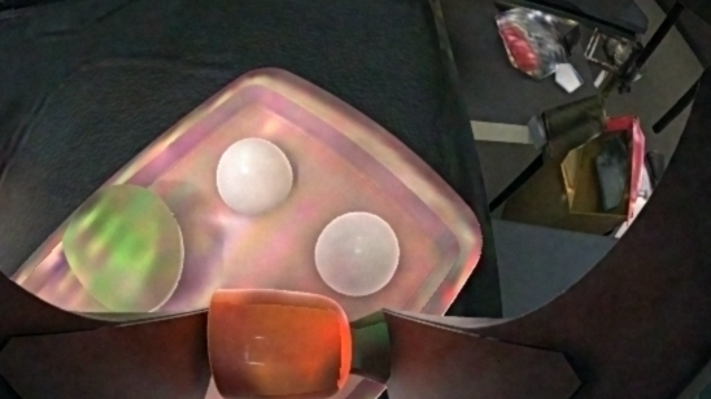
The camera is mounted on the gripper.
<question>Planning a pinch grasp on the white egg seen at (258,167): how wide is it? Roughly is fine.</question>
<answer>3 centimeters</answer>
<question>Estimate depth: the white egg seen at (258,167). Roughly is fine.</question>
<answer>14 centimeters</answer>
